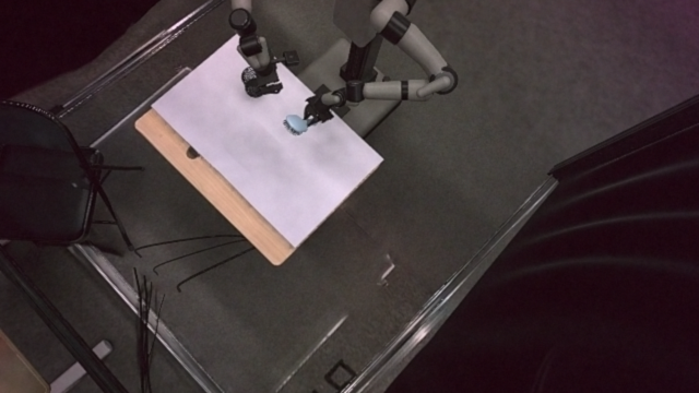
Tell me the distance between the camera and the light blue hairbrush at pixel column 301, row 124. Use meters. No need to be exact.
Roughly 1.5 m.

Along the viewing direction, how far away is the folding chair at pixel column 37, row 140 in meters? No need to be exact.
Roughly 1.7 m.

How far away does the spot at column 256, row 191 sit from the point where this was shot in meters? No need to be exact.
Roughly 1.7 m.

